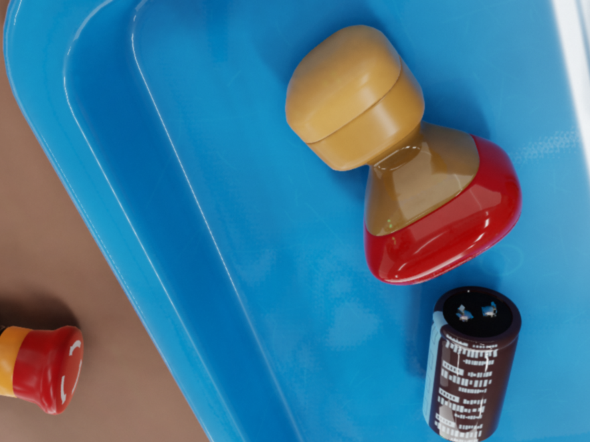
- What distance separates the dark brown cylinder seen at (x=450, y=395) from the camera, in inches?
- Approx. 10.6 inches
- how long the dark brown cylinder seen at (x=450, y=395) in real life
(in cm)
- Approx. 6.7 centimeters
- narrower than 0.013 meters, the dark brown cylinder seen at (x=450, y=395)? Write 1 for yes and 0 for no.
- 0
